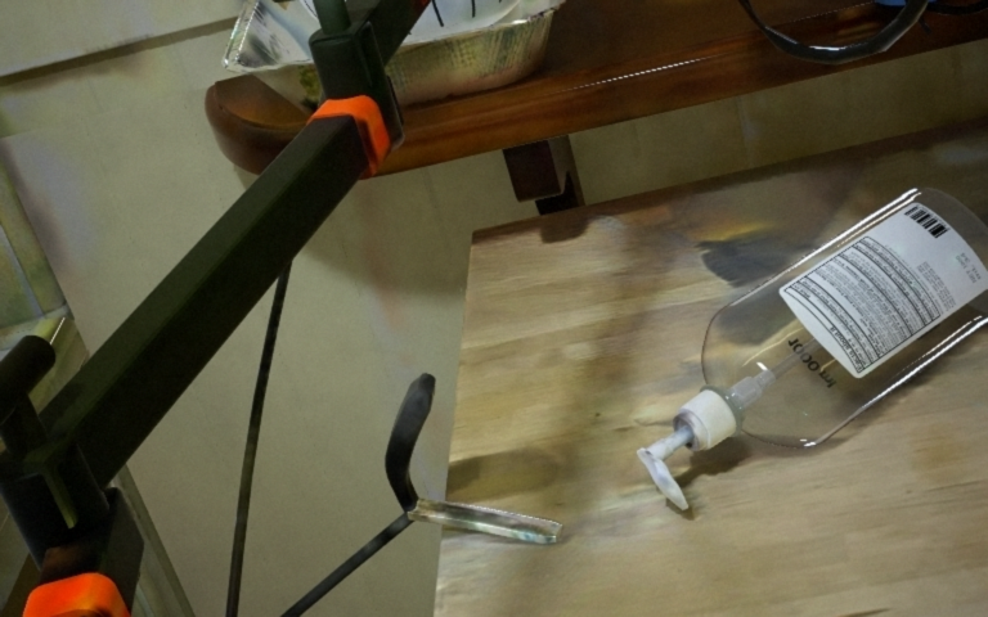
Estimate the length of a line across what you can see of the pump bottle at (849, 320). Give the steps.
True size ~ 9.7 cm
Endpoints: (807, 253), (894, 390)
Size in pixels = sqrt((894 - 807)**2 + (390 - 253)**2) = 162 px
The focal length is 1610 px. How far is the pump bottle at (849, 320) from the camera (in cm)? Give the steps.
Distance = focal length * true size / size in pixels = 1610 * 9.7 / 162 = 96.4 cm
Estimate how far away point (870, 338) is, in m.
0.936
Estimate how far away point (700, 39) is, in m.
1.123
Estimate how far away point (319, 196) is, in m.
0.586
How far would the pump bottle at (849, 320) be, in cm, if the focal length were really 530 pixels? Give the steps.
Distance = focal length * true size / size in pixels = 530 * 9.7 / 162 = 31.7 cm
